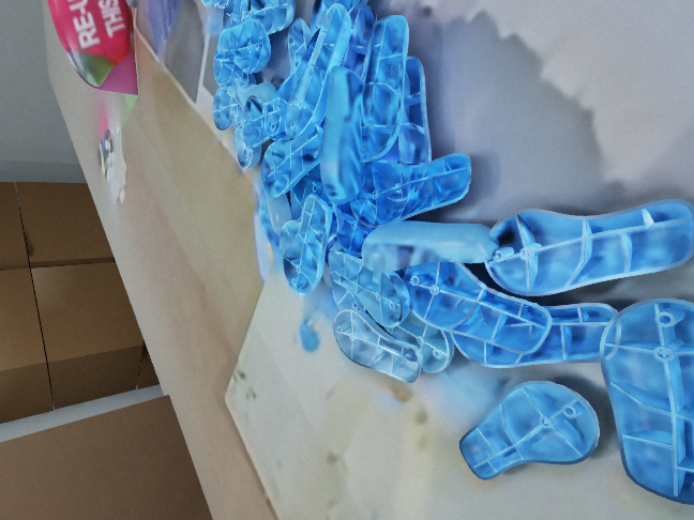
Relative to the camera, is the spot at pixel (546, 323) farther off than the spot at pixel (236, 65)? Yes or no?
no

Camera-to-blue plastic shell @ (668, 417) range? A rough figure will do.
around 0.15m

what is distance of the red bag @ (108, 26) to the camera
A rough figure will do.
around 0.60m

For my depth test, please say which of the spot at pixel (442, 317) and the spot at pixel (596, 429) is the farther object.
the spot at pixel (442, 317)

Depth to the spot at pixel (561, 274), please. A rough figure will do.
around 0.17m

